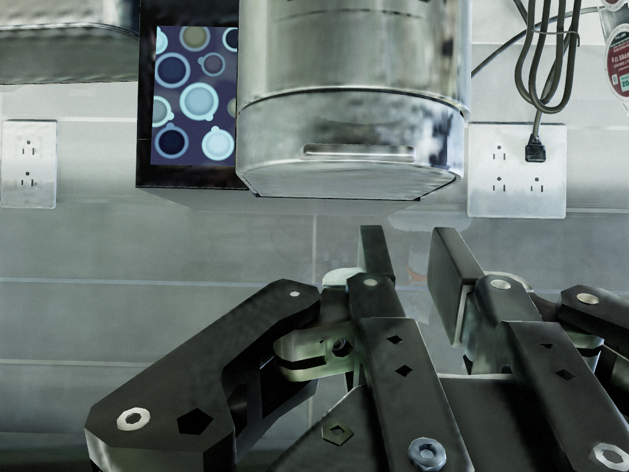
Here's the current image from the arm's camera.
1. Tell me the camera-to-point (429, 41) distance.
233 millimetres
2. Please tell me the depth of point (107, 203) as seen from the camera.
651 millimetres
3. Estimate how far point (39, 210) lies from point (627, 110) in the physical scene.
641 millimetres
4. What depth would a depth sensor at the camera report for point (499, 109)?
645 millimetres
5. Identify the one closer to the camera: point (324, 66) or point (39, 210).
Point (324, 66)
